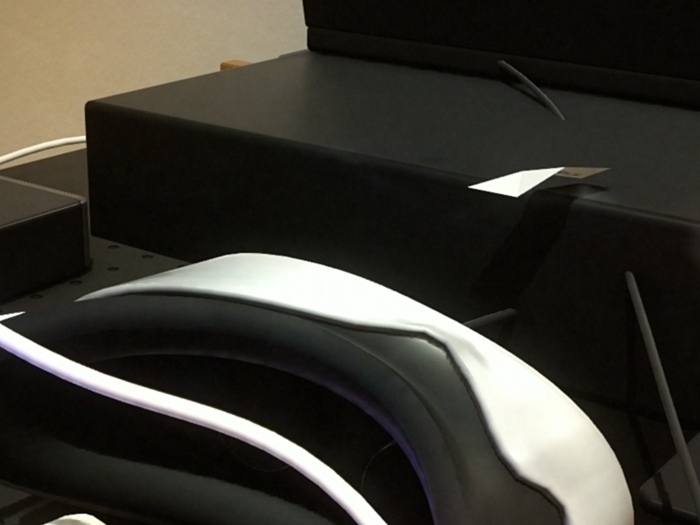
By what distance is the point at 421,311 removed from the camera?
16.89 inches

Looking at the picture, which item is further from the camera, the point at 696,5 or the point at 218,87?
the point at 218,87

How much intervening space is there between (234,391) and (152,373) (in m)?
0.029

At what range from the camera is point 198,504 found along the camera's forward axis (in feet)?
1.426

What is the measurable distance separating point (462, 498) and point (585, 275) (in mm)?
240

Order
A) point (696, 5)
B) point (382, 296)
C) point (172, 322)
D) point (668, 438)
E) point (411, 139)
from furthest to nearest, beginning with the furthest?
point (696, 5) > point (411, 139) > point (668, 438) > point (382, 296) > point (172, 322)

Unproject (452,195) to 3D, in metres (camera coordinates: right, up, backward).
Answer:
(0.045, 0.030, -0.594)

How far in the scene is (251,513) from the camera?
0.433 m

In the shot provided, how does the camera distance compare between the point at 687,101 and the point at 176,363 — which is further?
the point at 687,101

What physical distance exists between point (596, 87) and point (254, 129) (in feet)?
0.674

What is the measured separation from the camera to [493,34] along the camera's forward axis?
774 millimetres

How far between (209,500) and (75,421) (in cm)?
5.0

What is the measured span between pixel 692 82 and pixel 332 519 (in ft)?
1.246

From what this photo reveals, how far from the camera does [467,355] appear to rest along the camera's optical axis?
40.5 cm

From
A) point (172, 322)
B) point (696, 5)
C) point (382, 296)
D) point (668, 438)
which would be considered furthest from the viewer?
point (696, 5)

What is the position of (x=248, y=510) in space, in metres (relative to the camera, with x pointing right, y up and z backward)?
(-0.033, -0.080, -0.434)

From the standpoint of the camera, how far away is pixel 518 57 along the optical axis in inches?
30.40

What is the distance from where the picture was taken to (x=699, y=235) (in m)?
0.530

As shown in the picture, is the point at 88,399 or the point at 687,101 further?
the point at 687,101

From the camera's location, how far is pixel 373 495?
41.0 cm

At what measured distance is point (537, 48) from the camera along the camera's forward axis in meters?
0.761

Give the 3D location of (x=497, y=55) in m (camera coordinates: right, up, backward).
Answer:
(0.086, 0.121, -0.780)

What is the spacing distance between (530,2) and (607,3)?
47 millimetres
